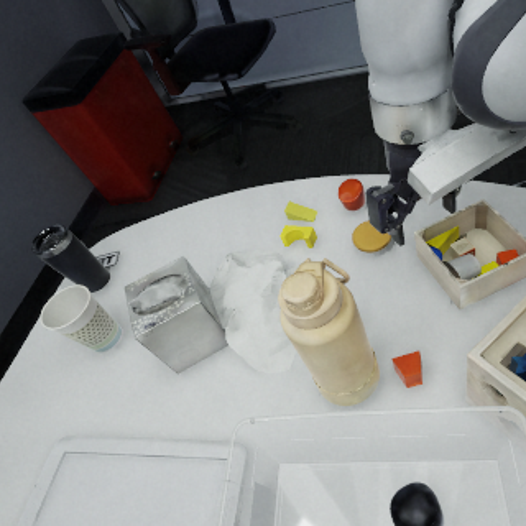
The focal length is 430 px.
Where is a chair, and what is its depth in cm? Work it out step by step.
Position in the image: (235, 45)
Edge pixels: (168, 91), (275, 27)
Size in pixels = sqrt((275 - 168)**2 + (91 - 27)**2) = 125 px
Real size ~ 60.6 cm
Depth = focal length * real size / size in pixels = 430 * 60.6 / 125 = 208.5 cm
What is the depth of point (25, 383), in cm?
77.8
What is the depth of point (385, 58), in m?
0.379
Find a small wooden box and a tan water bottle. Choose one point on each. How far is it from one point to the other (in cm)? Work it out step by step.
Small wooden box: at (493, 232), depth ~ 72.0 cm
Tan water bottle: at (341, 352), depth ~ 48.9 cm
Difference across the image ~ 30.9 cm
Depth difference = 72.0 - 48.9 = 23.1 cm
Total distance = sqrt(difference across the image**2 + depth difference**2) = sqrt(30.9**2 + 23.1**2) = 38.6 cm
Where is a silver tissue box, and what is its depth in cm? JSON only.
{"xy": [178, 313], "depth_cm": 62.4}
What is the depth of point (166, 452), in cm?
62.1
